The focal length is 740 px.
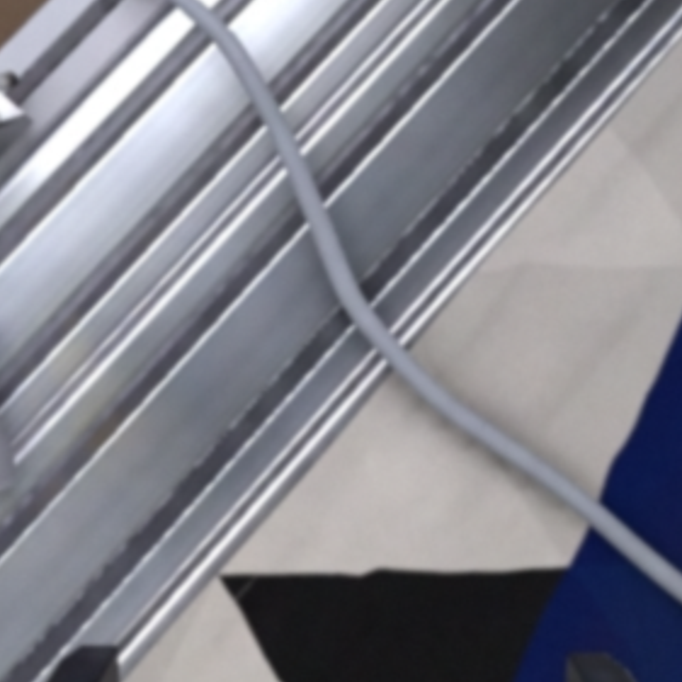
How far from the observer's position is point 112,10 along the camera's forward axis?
295 millimetres

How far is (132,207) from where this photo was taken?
0.286 m

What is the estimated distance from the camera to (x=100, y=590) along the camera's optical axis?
0.919ft

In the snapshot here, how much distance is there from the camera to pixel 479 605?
0.876 feet

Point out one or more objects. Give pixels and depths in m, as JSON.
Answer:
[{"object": "grey cord", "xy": [302, 185], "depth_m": 0.260}]

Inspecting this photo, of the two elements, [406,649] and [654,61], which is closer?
[406,649]

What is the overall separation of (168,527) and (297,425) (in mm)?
64

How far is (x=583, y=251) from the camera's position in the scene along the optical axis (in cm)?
28.3

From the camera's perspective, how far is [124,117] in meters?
0.300

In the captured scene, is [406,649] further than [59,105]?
No

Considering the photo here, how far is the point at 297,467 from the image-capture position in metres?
0.276

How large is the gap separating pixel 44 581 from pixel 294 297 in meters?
0.141

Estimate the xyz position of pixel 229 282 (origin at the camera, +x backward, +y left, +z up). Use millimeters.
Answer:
(-293, 45, 24)

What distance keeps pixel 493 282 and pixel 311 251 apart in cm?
7.0

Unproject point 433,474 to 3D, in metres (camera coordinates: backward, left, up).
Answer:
(-0.274, -0.034, -0.049)

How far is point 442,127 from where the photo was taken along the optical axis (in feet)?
0.953

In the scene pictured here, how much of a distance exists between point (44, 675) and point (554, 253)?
245 millimetres
